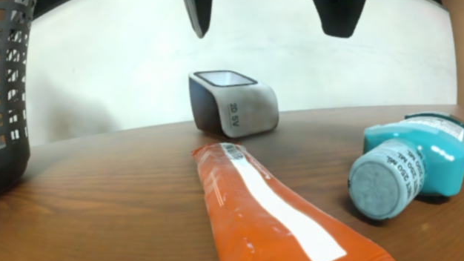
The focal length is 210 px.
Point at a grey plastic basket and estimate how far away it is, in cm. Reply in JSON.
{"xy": [12, 156], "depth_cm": 12.9}
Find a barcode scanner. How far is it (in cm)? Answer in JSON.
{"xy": [256, 111], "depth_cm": 25.8}
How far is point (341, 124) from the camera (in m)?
0.285
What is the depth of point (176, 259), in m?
0.073
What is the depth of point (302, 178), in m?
0.136
